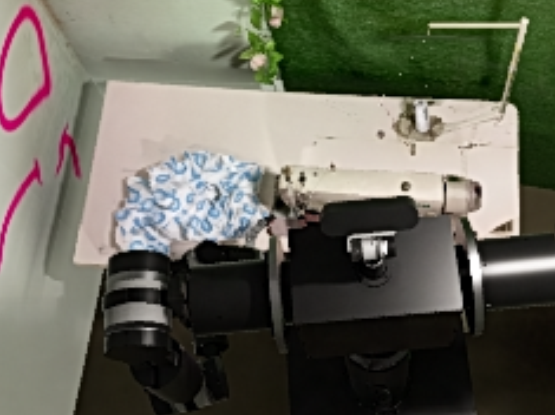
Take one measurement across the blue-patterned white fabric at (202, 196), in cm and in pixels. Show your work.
Physical span ~ 41.1 cm
Endpoints: (116, 216), (259, 184)
Span in pixels = sqrt((259 - 116)**2 + (216 - 184)**2) = 147 px
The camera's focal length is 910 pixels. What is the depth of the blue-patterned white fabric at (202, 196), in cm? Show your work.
Depth = focal length * physical span / span in pixels = 910 * 41.1 / 147 = 254.4 cm
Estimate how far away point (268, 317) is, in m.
1.670
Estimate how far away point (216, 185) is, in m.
2.524
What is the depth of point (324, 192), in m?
2.344
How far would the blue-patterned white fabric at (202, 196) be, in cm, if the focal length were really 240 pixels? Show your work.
Depth = focal length * physical span / span in pixels = 240 * 41.1 / 147 = 67.1 cm
